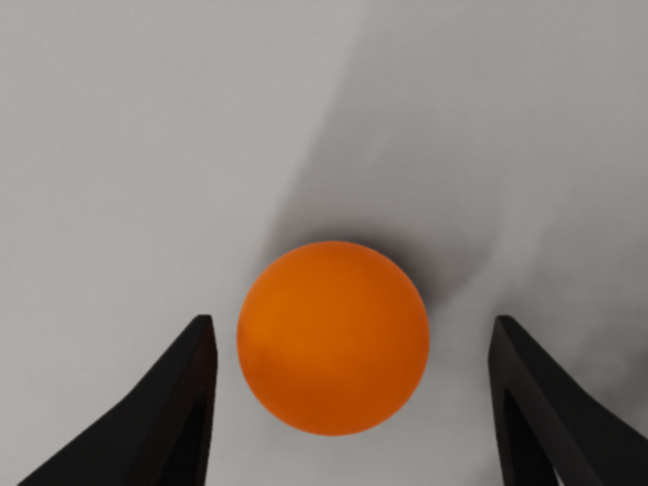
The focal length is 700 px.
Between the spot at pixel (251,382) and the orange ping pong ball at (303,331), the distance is 0.019 m.
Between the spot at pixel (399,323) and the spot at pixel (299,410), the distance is 0.025 m.
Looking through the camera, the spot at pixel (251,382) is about 0.139 m away.
